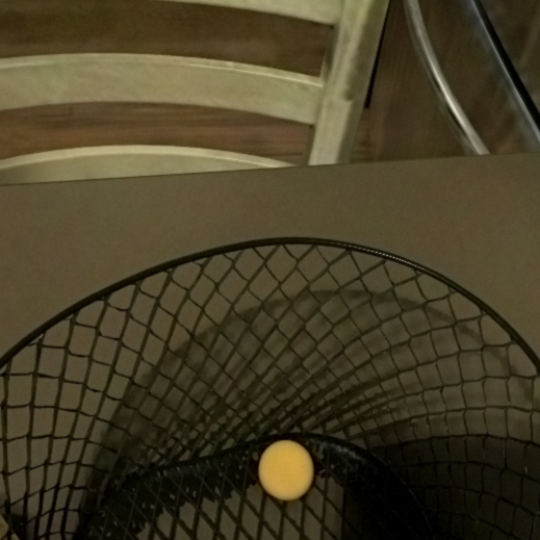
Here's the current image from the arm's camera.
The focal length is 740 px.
Does the yellow-orange round candy seen at column 277, row 466 measure wider than 0.4 inches across? (Y/N)
=> Y
Any idea how far the yellow-orange round candy seen at column 277, row 466 is from the black mesh basket seen at column 114, row 510 (inches)? Round it. Reply in plain English.
=> Somewhere around 3 inches.
